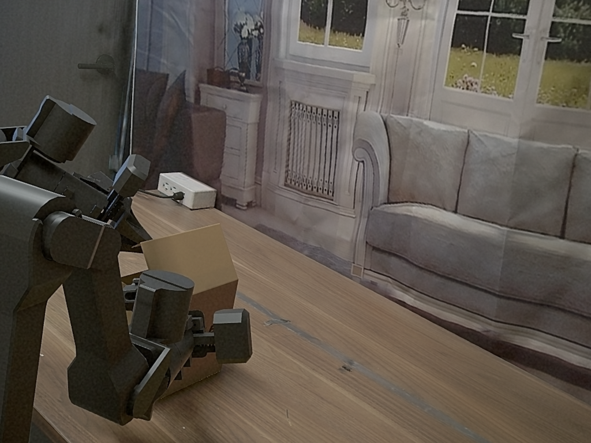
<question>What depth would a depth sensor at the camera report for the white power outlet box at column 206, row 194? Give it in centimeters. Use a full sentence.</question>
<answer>The photo places the white power outlet box at column 206, row 194 at a depth of 178 cm.</answer>
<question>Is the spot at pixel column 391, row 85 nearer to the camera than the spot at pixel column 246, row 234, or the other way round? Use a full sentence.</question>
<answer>Checking the spot at pixel column 246, row 234 against the spot at pixel column 391, row 85, the one with less depth is the spot at pixel column 391, row 85.</answer>
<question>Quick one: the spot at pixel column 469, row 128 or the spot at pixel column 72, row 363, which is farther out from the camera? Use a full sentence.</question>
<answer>Out of the spot at pixel column 72, row 363 and the spot at pixel column 469, row 128, the one further from the camera is the spot at pixel column 469, row 128.</answer>
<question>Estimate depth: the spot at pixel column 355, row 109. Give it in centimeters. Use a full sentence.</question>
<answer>From the lens, the spot at pixel column 355, row 109 is about 148 cm away.</answer>
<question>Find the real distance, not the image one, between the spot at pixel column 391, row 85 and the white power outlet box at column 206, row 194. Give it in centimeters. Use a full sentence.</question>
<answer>The 3D distance between the spot at pixel column 391, row 85 and the white power outlet box at column 206, row 194 comes to 57 cm.</answer>
